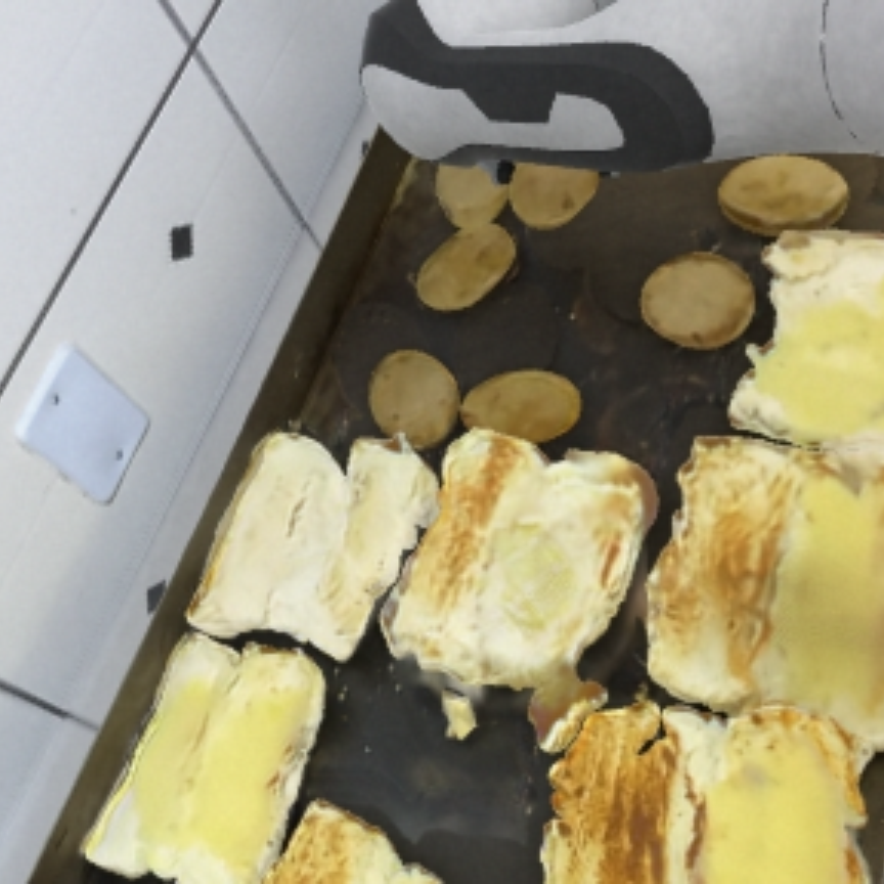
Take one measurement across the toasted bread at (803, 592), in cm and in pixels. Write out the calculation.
Physical size ≈ 16.3 cm
Edge pixels: (786, 708), (826, 451)
Size in pixels = √((826 - 786)² + (708 - 451)²) = 260 px
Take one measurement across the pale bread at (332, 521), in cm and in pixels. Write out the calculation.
Physical size ≈ 15.9 cm
Edge pixels: (279, 632), (372, 439)
Size in pixels = √((372 - 279)² + (632 - 439)²) = 214 px
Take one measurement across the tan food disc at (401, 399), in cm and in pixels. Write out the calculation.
Physical size ≈ 7.4 cm
Edge pixels: (368, 399), (459, 399)
Size in pixels = 459 - 368 = 91 px
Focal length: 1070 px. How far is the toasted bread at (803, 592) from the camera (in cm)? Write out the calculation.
Distance = focal length · physical size / size in pixels = 1070 · 16.3 / 260 = 67.1 cm
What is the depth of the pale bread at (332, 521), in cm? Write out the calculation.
Distance = focal length · physical size / size in pixels = 1070 · 15.9 / 214 = 79.5 cm
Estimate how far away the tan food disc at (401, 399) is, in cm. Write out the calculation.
Distance = focal length · physical size / size in pixels = 1070 · 7.4 / 91 = 87.0 cm
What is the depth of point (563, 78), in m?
0.45
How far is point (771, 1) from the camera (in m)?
0.38
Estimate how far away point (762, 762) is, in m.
0.59
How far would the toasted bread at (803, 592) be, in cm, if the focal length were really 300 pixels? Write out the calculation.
Distance = focal length · physical size / size in pixels = 300 · 16.3 / 260 = 18.8 cm
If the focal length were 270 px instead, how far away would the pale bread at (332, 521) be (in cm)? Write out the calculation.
Distance = focal length · physical size / size in pixels = 270 · 15.9 / 214 = 20.1 cm
